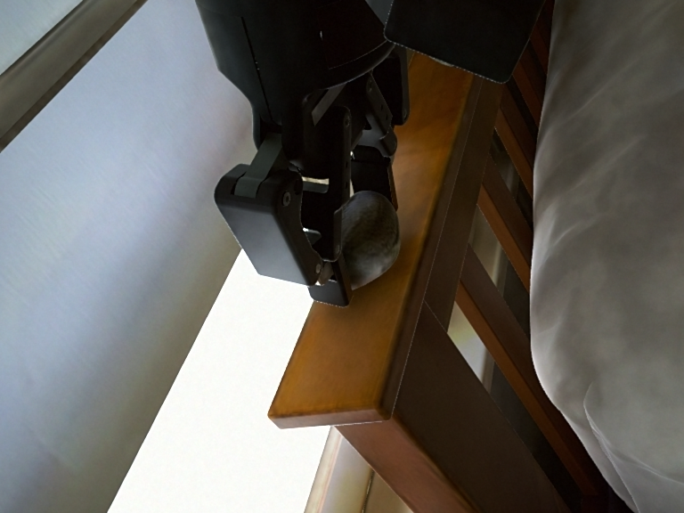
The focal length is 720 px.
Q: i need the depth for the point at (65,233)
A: approximately 33.0 cm
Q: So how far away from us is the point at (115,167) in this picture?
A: approximately 36.4 cm
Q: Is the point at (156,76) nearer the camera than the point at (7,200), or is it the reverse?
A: the point at (7,200)
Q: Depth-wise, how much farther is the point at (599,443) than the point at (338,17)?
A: approximately 21.2 cm
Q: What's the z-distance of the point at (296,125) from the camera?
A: approximately 26.9 cm
